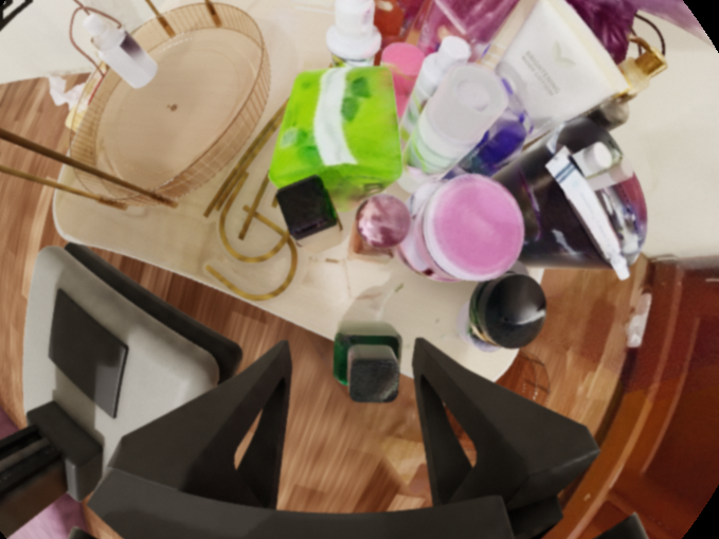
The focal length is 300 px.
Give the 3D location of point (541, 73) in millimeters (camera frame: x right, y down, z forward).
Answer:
(118, -124, 137)

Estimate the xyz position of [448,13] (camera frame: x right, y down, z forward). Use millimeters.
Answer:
(69, -189, 157)

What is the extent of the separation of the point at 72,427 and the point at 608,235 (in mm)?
763

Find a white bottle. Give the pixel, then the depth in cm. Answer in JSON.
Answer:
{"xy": [128, 66], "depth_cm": 19.4}

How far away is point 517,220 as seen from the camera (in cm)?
16.4

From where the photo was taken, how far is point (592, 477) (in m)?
0.47

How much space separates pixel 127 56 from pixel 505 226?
0.38 m

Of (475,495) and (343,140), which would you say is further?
(343,140)

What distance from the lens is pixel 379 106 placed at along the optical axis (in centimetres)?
17.9

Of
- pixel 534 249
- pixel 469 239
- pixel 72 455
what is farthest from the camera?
pixel 72 455

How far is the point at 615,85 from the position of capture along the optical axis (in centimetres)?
9.9

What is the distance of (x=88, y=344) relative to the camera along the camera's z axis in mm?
324

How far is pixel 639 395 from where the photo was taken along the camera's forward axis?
46.6 centimetres

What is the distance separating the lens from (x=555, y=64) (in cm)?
12.4

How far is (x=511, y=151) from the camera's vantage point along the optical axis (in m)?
0.16

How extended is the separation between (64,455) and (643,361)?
4.101 feet

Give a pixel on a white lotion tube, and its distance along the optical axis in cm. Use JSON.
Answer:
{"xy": [557, 64], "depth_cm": 12.3}

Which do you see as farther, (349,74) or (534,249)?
(534,249)

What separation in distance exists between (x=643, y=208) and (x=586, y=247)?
0.08 meters
